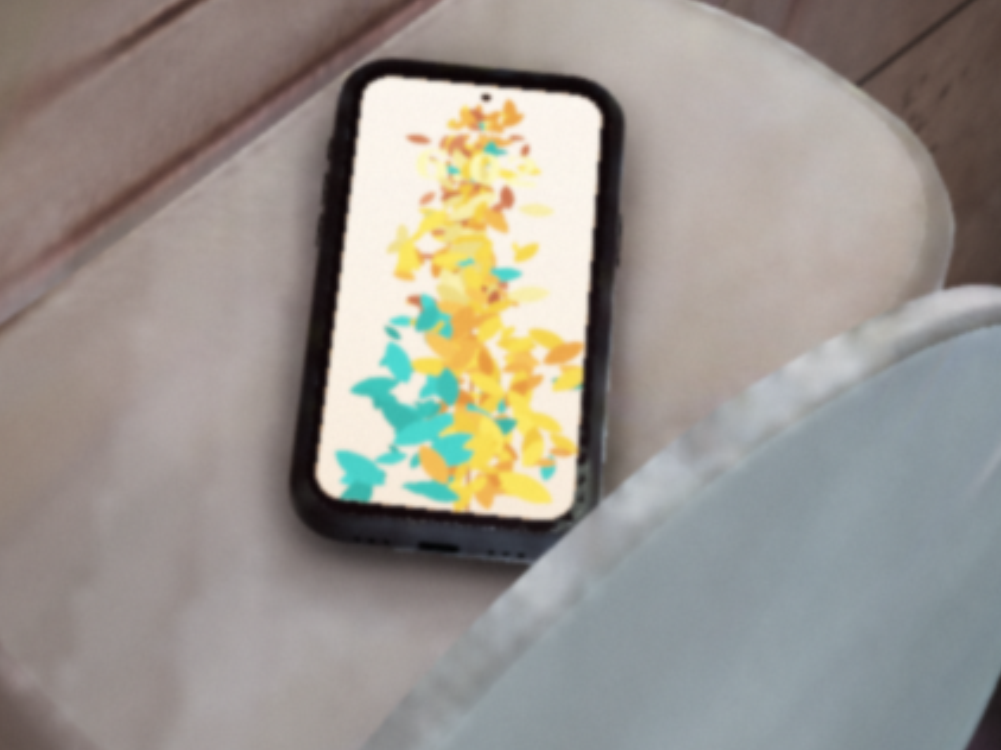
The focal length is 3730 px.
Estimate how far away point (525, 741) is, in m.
0.955
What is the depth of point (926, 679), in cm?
119.5
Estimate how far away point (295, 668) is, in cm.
97.9
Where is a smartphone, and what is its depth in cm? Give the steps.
Position in the image: (458, 428)
Endpoints: (311, 294), (611, 325)
Span in the image = √((611 − 311)² + (325 − 294)²) = 302 px
True span ≈ 8.4 cm
Distance = focal length × true span ÷ span in the image = 3730 × 8.4 ÷ 302 = 103.7 cm
